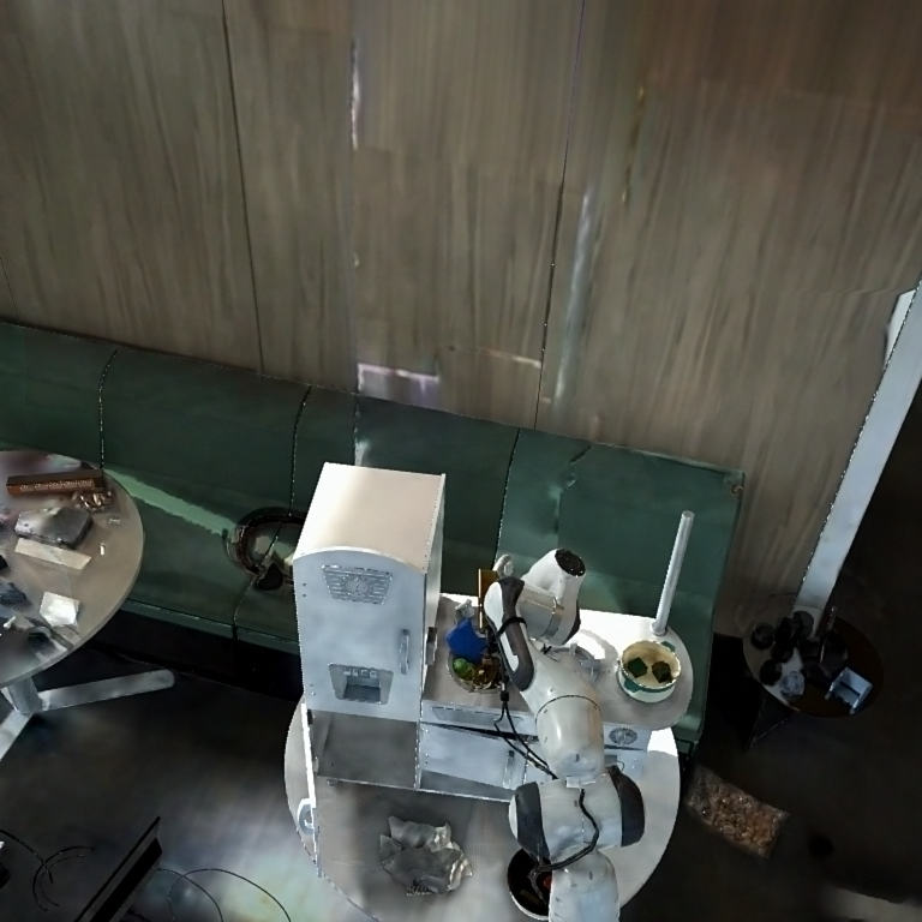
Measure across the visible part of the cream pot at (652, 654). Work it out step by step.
Real size ≈ 13.5 cm
Edges: (647, 702), (651, 641)
Size in pixels = √((651 - 647)² + (702 - 641)²) = 61 px
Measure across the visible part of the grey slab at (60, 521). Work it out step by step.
Real size ≈ 21.8 cm
Edges: (20, 512), (86, 528)
Size in pixels = √((86 - 20)² + (528 - 512)²) = 68 px
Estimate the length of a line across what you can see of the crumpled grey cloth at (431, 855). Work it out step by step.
Real size ≈ 20.4 cm
Edges: (379, 852), (466, 858)
Size in pixels = √((466 - 379)² + (858 - 852)²) = 87 px
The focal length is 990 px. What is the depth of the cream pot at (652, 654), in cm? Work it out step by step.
Depth = focal length × real size / size in pixels = 990 × 13.5 / 61 = 219.1 cm
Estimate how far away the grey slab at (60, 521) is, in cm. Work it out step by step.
Depth = focal length × real size / size in pixels = 990 × 21.8 / 68 = 317.4 cm
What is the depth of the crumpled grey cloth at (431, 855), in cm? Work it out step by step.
Depth = focal length × real size / size in pixels = 990 × 20.4 / 87 = 232.1 cm
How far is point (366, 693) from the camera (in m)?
2.16
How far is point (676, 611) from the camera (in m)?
3.31
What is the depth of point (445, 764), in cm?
225.7
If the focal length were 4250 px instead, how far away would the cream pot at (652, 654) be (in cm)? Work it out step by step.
Depth = focal length × real size / size in pixels = 4250 × 13.5 / 61 = 940.6 cm
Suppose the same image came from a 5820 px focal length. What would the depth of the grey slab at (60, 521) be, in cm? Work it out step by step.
Depth = focal length × real size / size in pixels = 5820 × 21.8 / 68 = 1865.8 cm
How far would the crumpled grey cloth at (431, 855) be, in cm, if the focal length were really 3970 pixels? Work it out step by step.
Depth = focal length × real size / size in pixels = 3970 × 20.4 / 87 = 930.9 cm
